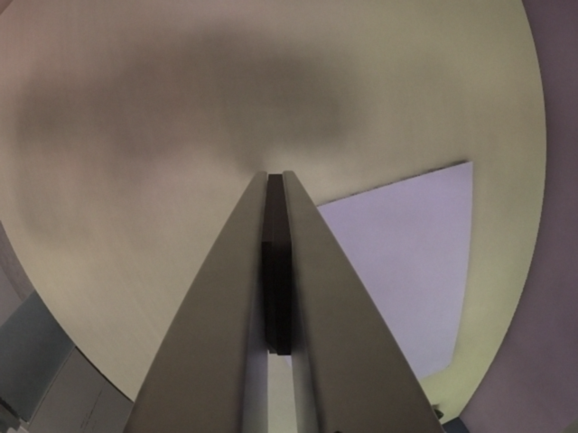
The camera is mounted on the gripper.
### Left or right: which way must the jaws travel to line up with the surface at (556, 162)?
Right.

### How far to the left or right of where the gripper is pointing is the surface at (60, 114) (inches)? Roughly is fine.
7 inches to the left.

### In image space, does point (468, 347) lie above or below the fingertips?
Below.

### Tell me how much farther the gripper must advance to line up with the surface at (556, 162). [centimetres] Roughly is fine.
6 centimetres.

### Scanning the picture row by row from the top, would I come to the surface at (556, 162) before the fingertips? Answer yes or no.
Yes.

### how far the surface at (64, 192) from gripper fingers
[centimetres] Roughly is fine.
19 centimetres.

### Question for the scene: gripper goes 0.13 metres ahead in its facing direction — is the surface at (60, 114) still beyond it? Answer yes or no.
No.

